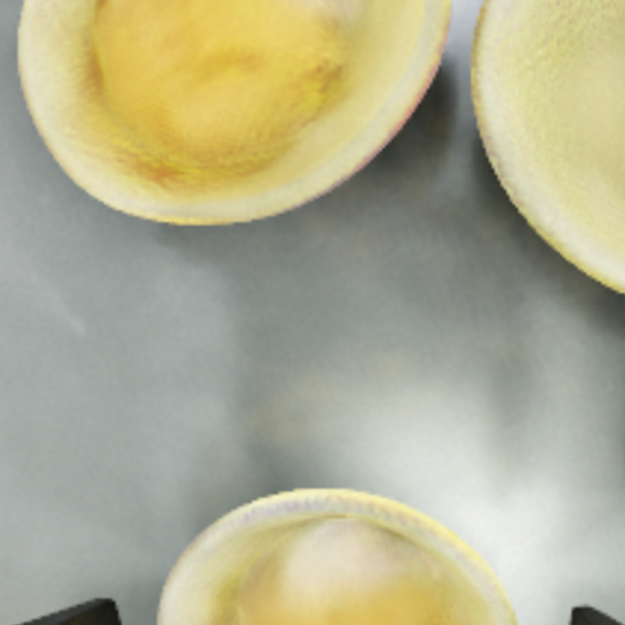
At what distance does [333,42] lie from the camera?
3.55 inches

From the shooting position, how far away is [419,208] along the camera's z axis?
0.325ft

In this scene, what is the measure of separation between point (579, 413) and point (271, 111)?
0.206 feet

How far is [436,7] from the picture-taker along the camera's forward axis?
7.0cm

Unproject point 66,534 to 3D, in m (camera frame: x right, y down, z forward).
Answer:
(-0.046, 0.038, 0.119)

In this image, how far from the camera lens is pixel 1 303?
0.368ft

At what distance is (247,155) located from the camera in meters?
0.087

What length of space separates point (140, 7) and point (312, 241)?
4.2 cm

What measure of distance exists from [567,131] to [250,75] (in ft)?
0.138

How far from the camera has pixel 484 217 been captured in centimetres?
9.8

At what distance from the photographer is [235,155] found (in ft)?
0.283

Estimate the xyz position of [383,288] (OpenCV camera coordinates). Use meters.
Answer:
(0.010, -0.003, 0.102)

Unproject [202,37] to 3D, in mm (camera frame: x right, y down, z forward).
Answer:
(-14, -33, 79)

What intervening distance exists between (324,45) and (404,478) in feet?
0.214

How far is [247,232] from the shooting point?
0.340 ft

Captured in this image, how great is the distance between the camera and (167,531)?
0.116 meters
